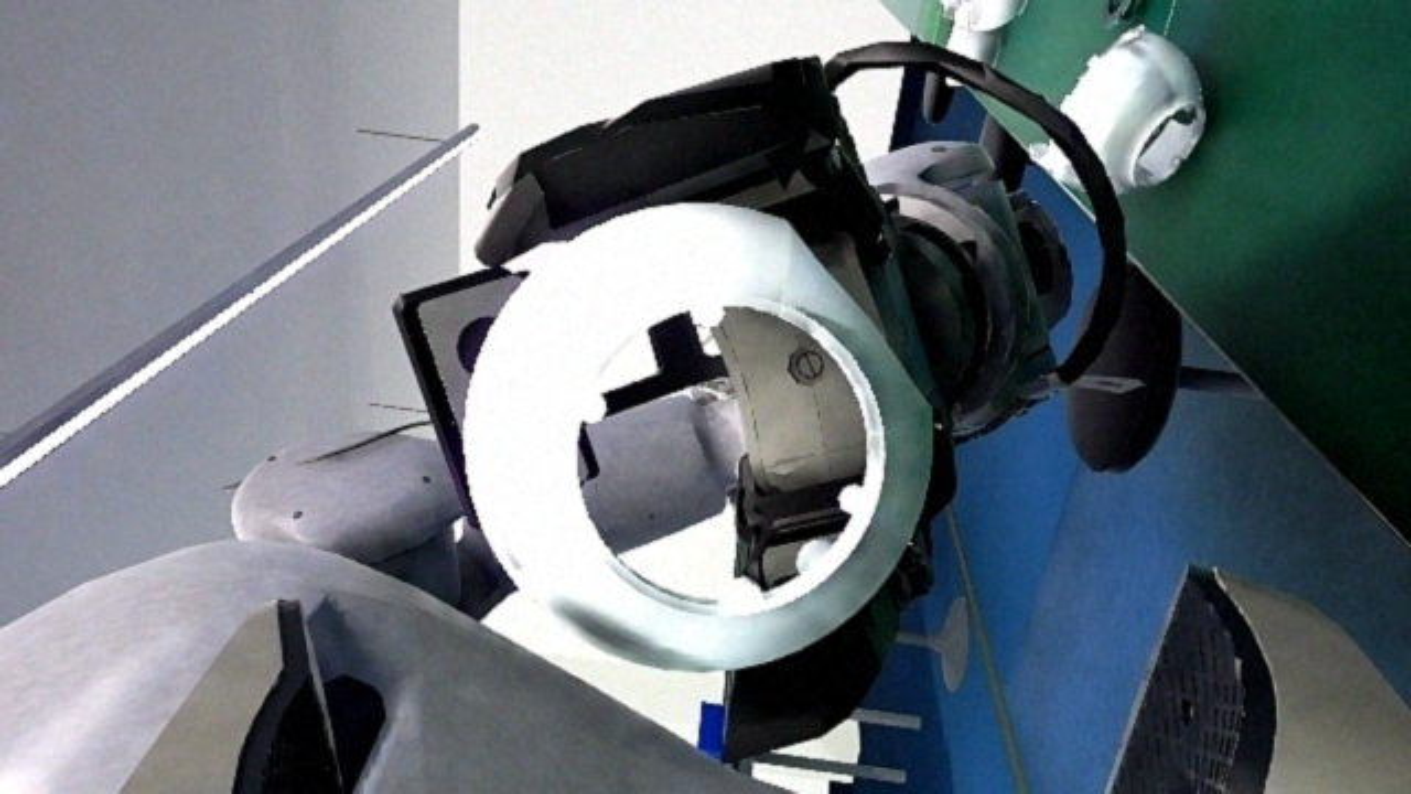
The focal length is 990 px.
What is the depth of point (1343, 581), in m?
1.659
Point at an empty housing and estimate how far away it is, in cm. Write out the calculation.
Position in the image: (752, 263)
Endpoints: (538, 268), (839, 625)
Size in the image = sqrt((839 - 538)**2 + (625 - 268)**2) = 467 px
True size ~ 6.8 cm
Distance = focal length * true size / size in the image = 990 * 6.8 / 467 = 14.4 cm
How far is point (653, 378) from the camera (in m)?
0.298
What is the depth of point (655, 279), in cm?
13.5
